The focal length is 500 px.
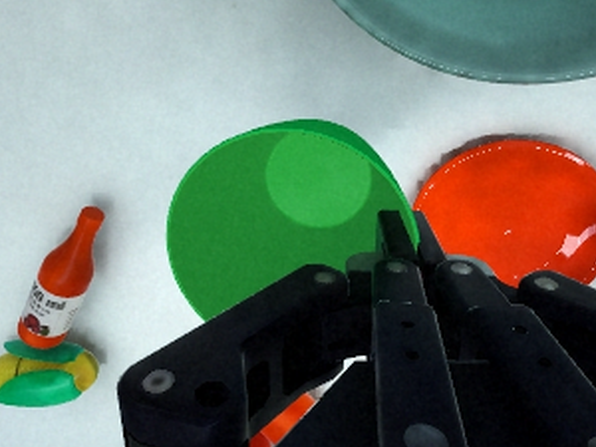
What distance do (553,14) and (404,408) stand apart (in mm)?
166

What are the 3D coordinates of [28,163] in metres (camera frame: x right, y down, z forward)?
(-0.170, -0.038, 0.313)

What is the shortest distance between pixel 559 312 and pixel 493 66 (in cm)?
8.5

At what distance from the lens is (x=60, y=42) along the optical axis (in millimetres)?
276

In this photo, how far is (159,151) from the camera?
0.292m

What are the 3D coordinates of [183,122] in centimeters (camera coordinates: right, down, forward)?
(-6.5, -5.7, 28.1)

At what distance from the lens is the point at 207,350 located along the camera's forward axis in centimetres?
9.5

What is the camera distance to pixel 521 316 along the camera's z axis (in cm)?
10.0

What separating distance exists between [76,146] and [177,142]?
6.7cm

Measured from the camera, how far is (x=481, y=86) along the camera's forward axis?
0.800 feet

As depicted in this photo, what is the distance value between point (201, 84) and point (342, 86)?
0.252 ft

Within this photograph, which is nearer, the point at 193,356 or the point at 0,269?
the point at 193,356

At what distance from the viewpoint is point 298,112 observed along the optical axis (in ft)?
0.874

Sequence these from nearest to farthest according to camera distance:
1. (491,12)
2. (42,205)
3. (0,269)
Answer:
(491,12) → (42,205) → (0,269)

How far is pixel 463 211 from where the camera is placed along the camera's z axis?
0.268 metres

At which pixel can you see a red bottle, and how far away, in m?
(58, 271), 0.304 m

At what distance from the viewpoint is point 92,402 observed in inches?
15.43

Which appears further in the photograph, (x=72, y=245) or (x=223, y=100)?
(x=72, y=245)
